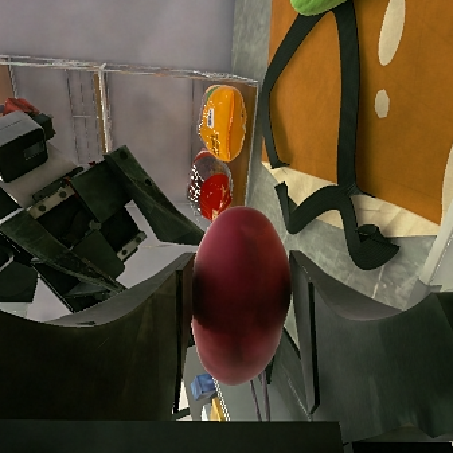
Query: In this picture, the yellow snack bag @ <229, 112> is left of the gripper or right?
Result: left
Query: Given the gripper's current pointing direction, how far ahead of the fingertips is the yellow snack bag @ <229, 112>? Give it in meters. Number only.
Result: 0.374
